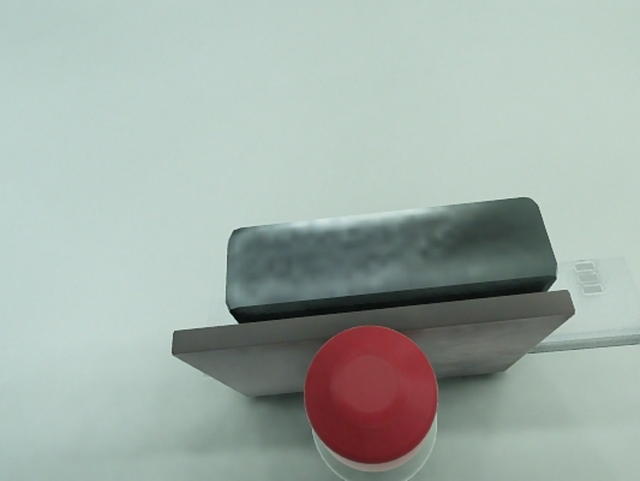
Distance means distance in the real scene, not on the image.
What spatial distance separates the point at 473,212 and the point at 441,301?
0.149 feet

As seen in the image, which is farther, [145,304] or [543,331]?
[145,304]

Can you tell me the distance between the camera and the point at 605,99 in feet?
1.357

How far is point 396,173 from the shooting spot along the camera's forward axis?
1.317 feet

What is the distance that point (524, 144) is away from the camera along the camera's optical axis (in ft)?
1.314

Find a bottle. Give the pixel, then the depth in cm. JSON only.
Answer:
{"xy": [354, 414], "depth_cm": 15.7}

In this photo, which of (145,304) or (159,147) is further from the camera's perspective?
(159,147)

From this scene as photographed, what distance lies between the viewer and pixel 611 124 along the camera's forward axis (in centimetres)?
40.0

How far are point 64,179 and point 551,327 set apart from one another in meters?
0.414

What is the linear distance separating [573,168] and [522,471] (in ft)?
0.775

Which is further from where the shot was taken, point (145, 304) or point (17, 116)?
point (17, 116)

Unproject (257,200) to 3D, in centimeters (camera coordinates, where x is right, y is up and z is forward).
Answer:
(-5.2, 3.4, 40.5)

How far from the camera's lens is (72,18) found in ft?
1.816

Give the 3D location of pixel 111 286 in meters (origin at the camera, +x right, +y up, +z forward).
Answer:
(-0.163, -0.036, 0.382)

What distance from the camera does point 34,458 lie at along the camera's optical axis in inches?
12.84

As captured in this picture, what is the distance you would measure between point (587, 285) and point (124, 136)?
1.360 feet

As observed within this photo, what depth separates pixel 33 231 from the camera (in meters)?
0.416

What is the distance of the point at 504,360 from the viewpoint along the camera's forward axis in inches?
10.93
